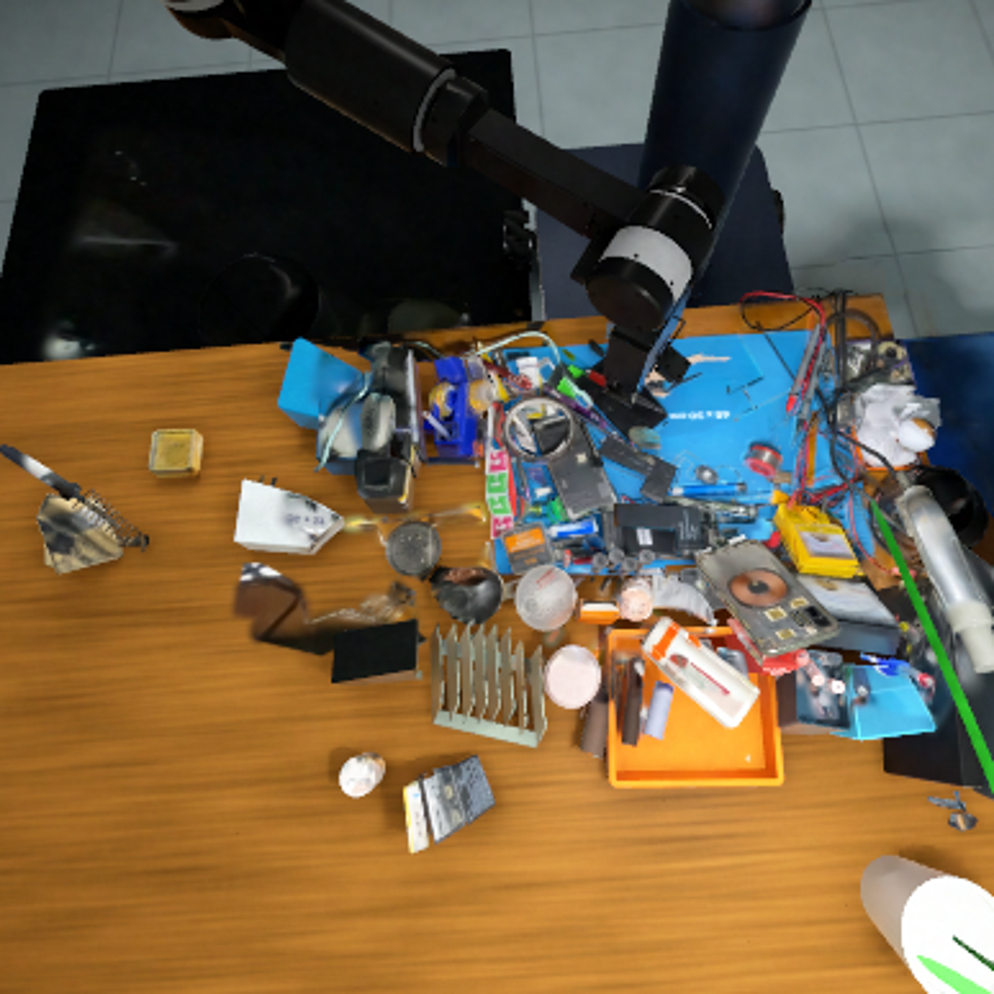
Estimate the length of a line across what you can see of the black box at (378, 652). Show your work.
Real size ≈ 8.9 cm
Opposite edges: (334, 657), (418, 649)
Apparent size = sqrt((418 - 334)^2 + (657 - 649)^2) = 84 px
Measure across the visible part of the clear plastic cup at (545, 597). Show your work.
Real size ≈ 6.8 cm
Opposite edges: (545, 565), (545, 631)
Apparent size = 631 - 565 = 66 px
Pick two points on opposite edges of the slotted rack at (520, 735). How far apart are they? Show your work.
Real size ≈ 12.0 cm
Opposite edges: (432, 685), (541, 685)
Apparent size = 541 - 432 = 109 px
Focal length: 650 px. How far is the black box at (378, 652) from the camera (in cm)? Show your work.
Distance = focal length * real size / apparent size = 650 * 8.9 / 84 = 68.9 cm
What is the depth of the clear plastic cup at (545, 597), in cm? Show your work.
Distance = focal length * real size / apparent size = 650 * 6.8 / 66 = 67.0 cm
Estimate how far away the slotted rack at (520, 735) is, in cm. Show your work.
Distance = focal length * real size / apparent size = 650 * 12.0 / 109 = 71.6 cm
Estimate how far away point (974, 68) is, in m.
1.711
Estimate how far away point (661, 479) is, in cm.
79.1
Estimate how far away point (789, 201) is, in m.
1.608
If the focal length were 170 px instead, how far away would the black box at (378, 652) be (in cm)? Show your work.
Distance = focal length * real size / apparent size = 170 * 8.9 / 84 = 18.0 cm
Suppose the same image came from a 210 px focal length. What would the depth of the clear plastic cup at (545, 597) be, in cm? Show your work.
Distance = focal length * real size / apparent size = 210 * 6.8 / 66 = 21.6 cm
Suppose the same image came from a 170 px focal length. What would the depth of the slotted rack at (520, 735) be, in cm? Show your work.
Distance = focal length * real size / apparent size = 170 * 12.0 / 109 = 18.7 cm
